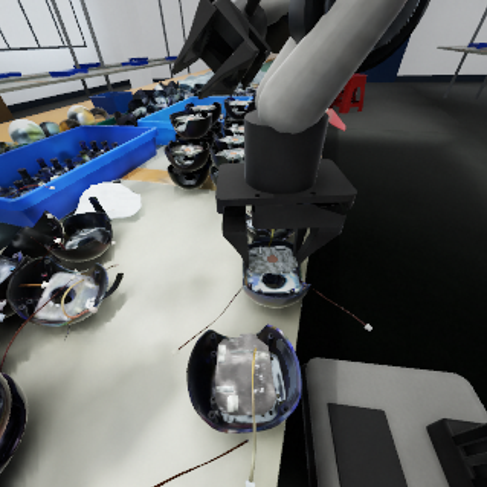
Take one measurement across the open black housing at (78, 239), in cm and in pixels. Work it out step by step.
True size ≈ 8.7 cm
Endpoints: (58, 257), (107, 215)
Size in pixels = √((107 - 58)² + (257 - 215)²) = 65 px
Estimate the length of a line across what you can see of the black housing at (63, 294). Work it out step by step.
True size ≈ 6.9 cm
Endpoints: (60, 326), (66, 268)
Size in pixels = √((66 - 60)² + (326 - 268)²) = 58 px
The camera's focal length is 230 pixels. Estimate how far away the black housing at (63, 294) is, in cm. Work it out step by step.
Distance from the camera = focal length · true size / size in pixels = 230 · 6.9 / 58 = 27.4 cm
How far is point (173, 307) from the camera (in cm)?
26.7
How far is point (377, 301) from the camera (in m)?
1.120
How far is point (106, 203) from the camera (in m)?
0.416
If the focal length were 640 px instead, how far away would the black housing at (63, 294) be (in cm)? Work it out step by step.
Distance from the camera = focal length · true size / size in pixels = 640 · 6.9 / 58 = 76.1 cm
